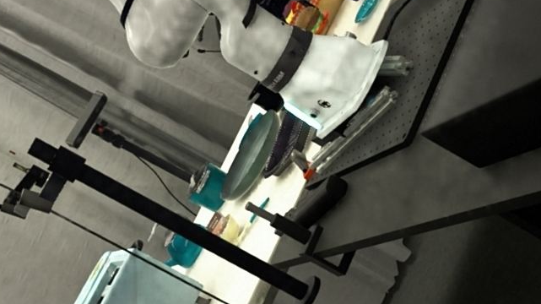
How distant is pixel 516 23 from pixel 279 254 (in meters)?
0.910

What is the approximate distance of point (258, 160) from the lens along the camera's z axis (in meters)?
2.438

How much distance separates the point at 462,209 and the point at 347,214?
0.442 metres

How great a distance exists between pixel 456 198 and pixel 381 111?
459 millimetres

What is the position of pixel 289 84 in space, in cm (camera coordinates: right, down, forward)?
(3.3, -11.6, 183.3)

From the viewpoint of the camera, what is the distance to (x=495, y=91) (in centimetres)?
112.1

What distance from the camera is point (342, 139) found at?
6.076 feet

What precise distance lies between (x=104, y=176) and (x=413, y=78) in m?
0.520

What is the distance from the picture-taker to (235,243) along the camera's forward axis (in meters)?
2.323

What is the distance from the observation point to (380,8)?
2.266 m

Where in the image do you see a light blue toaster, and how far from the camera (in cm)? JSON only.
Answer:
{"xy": [136, 295], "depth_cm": 222.4}

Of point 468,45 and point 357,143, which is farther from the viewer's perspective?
point 357,143

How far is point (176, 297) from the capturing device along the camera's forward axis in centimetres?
224.8

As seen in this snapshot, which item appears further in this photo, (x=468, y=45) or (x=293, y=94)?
(x=293, y=94)

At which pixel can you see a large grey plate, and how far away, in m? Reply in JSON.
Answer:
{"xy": [246, 160], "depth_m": 2.664}

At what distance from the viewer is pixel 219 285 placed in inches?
89.74

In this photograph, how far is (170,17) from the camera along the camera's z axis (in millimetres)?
1782

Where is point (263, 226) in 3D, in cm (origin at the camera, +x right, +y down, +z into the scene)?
(-1.4, 15.5, 219.6)
